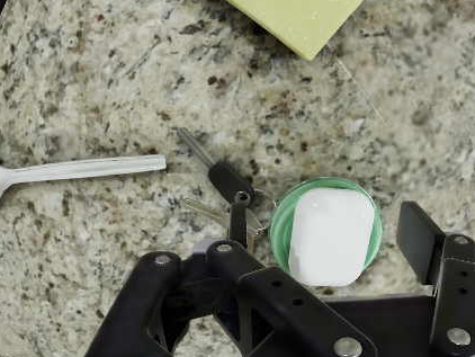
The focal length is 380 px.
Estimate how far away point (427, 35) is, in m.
0.19
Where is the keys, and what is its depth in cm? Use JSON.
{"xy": [221, 170], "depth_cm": 21.8}
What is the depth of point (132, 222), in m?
0.24
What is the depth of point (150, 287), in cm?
9.8
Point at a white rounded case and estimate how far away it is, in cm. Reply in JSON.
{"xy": [317, 251], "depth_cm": 20.7}
